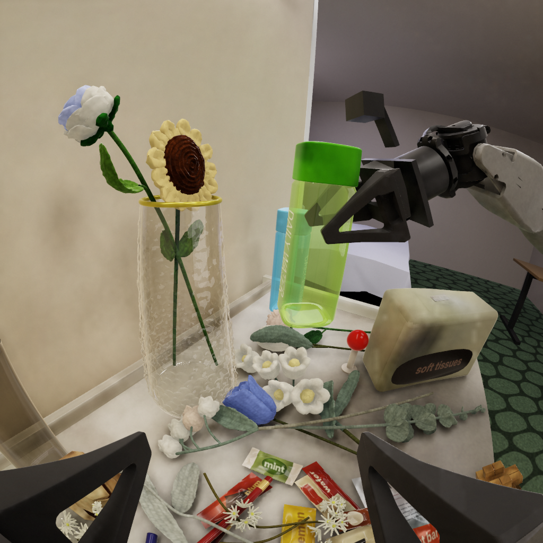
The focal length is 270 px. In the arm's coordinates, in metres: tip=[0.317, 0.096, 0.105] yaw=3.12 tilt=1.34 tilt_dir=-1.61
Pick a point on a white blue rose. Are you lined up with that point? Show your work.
White blue rose: pixel (83, 124)
Going straight down, the gripper lands at: (246, 524)
Gap right in the image ~ -0.126 m
Gap up in the image ~ 0.095 m
Image right, in the arm's axes = (cos(yaw), sin(yaw)) = (cos(3.12), sin(3.12)) = (-1.000, 0.022)
Image up, in the arm's axes = (-sin(yaw), cos(yaw)) = (-0.022, -1.000)
Move = gap right * image right + gap up * image up = -0.126 * (-1.000, 0.022) + 0.095 * (-0.022, -1.000) = (0.124, -0.098) m
Target = tip + move = (0.317, 0.096) + (0.124, -0.098) = (0.441, -0.002) m
Length of the move = sqrt(0.124**2 + (-0.098)**2) = 0.158 m
Lined up (within 0.02 m)? 0.158 >= 0.02, so no
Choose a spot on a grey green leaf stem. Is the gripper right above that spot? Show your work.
Grey green leaf stem: pixel (188, 478)
Going straight down, the gripper lands at: (246, 524)
Gap right in the image ~ -0.057 m
Gap up in the image ~ 0.049 m
Image right, in the arm's axes = (cos(yaw), sin(yaw)) = (cos(3.12), sin(3.12)) = (-1.000, 0.022)
Image up, in the arm's axes = (-sin(yaw), cos(yaw)) = (-0.022, -1.000)
Move = gap right * image right + gap up * image up = -0.057 * (-1.000, 0.022) + 0.049 * (-0.022, -1.000) = (0.056, -0.050) m
Target = tip + move = (0.317, 0.096) + (0.056, -0.050) = (0.373, 0.046) m
Length of the move = sqrt(0.056**2 + (-0.050)**2) = 0.075 m
Lined up (within 0.02 m)? 0.075 >= 0.02, so no
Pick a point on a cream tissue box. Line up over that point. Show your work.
Cream tissue box: pixel (396, 357)
Going straight down, the gripper lands at: (246, 524)
Gap right in the image ~ 0.173 m
Gap up in the image ~ 0.179 m
Image right, in the arm's axes = (cos(yaw), sin(yaw)) = (cos(3.12), sin(3.12)) = (-1.000, 0.022)
Image up, in the arm's axes = (-sin(yaw), cos(yaw)) = (-0.022, -1.000)
Move = gap right * image right + gap up * image up = 0.173 * (-1.000, 0.022) + 0.179 * (-0.022, -1.000) = (-0.177, -0.175) m
Target = tip + move = (0.317, 0.096) + (-0.177, -0.175) = (0.140, -0.079) m
Length of the move = sqrt((-0.177)**2 + (-0.175)**2) = 0.249 m
Lined up before moving (within 0.02 m)? 0.249 >= 0.02, so no
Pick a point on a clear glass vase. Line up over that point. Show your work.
Clear glass vase: pixel (185, 324)
Going straight down, the gripper lands at: (246, 524)
Gap right in the image ~ -0.065 m
Gap up in the image ~ 0.134 m
Image right, in the arm's axes = (cos(yaw), sin(yaw)) = (cos(3.12), sin(3.12)) = (-1.000, 0.022)
Image up, in the arm's axes = (-sin(yaw), cos(yaw)) = (-0.022, -1.000)
Move = gap right * image right + gap up * image up = -0.065 * (-1.000, 0.022) + 0.134 * (-0.022, -1.000) = (0.062, -0.135) m
Target = tip + move = (0.317, 0.096) + (0.062, -0.135) = (0.379, -0.039) m
Length of the move = sqrt(0.062**2 + (-0.135)**2) = 0.149 m
Lined up before moving (within 0.02 m)? 0.149 >= 0.02, so no
